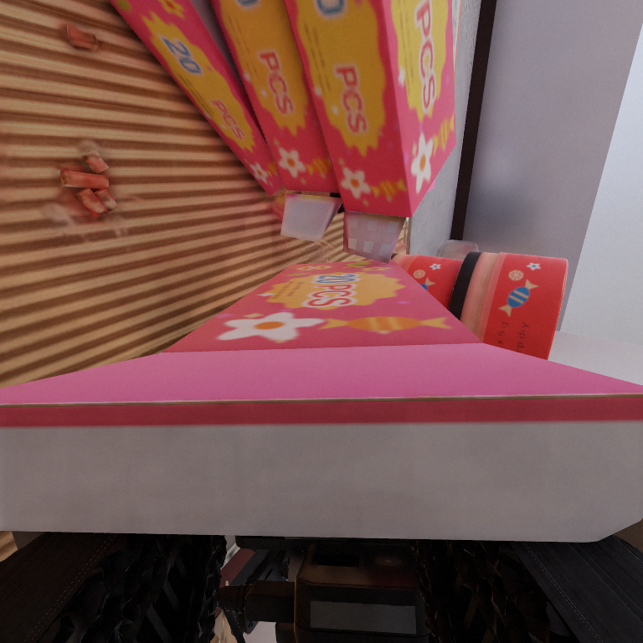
(1) distance camera the point at [136, 35]
Reply in plain English.
Solution: 203 millimeters, roughly.
(2) Is the point at [451, 270] nearer the camera than the point at [43, 359], or is it the reverse? Reply in plain English.
Solution: the point at [43, 359]
(3) Let me know the depth of the point at [90, 13]. Reply in plain English.
Solution: Depth: 184 millimeters.
(4) The point at [84, 8] closer than the point at [405, 255]?
Solution: Yes.
(5) Kindly provide the distance between the point at [110, 322] and the point at [405, 255]. Reply in plain English.
Solution: approx 453 millimeters
